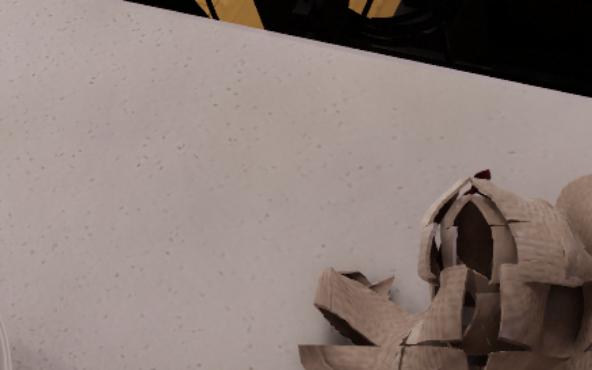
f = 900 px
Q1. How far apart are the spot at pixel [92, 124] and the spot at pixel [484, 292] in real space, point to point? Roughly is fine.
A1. ~33 cm

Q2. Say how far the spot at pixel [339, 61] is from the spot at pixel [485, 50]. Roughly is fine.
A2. I get 103 cm.

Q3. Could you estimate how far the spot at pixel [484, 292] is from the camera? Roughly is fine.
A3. It's roughly 45 cm from the lens.

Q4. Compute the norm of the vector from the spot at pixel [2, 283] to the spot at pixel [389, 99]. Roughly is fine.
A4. The distance is about 28 cm.

